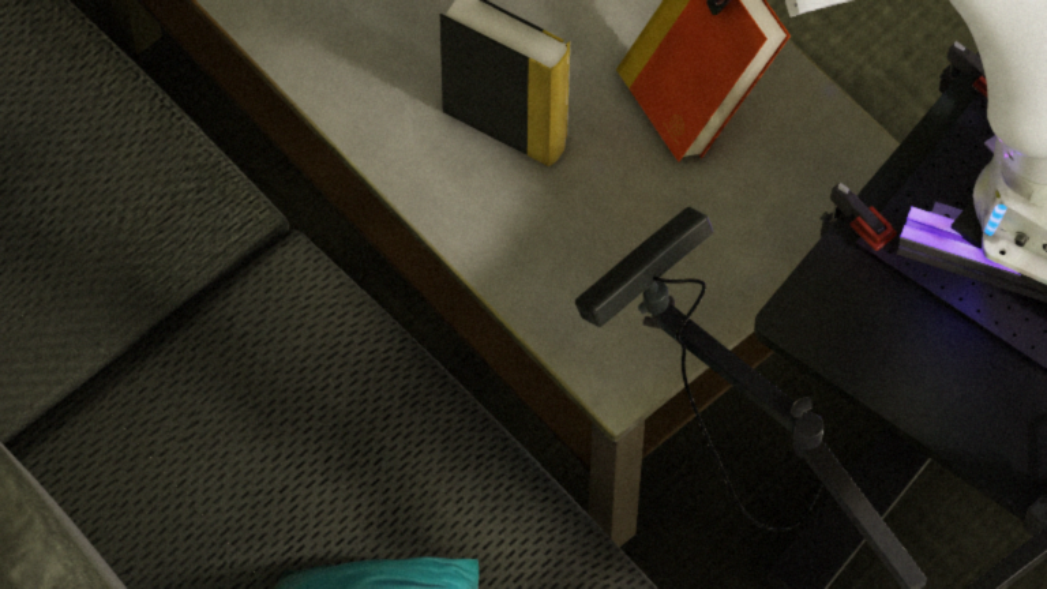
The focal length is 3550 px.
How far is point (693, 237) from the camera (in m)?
3.935
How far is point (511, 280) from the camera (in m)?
4.501
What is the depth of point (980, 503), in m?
4.849
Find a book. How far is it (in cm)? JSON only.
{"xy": [498, 55], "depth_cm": 439.7}
